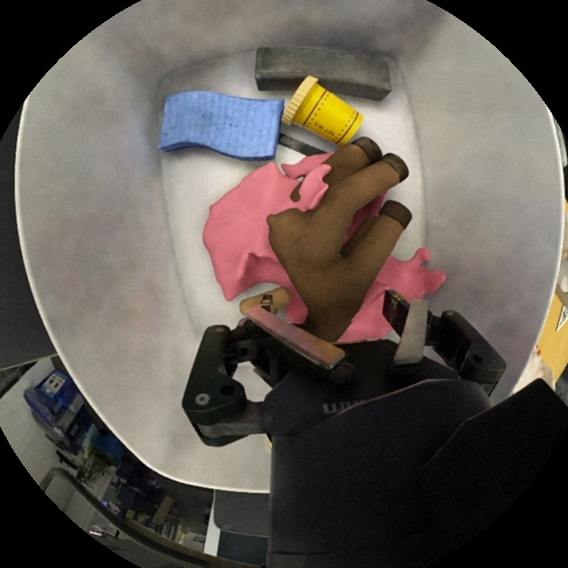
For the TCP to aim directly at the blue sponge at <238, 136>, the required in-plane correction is 0.075 meters to the left and 0.133 meters up.
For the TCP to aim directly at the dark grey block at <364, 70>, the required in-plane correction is 0.036 meters to the right and 0.208 meters up.
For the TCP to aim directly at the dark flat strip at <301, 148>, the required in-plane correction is 0.021 meters to the left and 0.125 meters up.
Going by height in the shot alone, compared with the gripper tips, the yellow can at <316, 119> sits higher.
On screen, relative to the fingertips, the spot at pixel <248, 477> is lower.
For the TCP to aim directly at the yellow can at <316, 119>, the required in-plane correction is 0.011 meters to the left and 0.143 meters up.
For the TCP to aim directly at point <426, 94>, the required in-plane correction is 0.098 meters to the right and 0.196 meters up.
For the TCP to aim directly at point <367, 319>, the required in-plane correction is 0.039 meters to the right and 0.025 meters down.
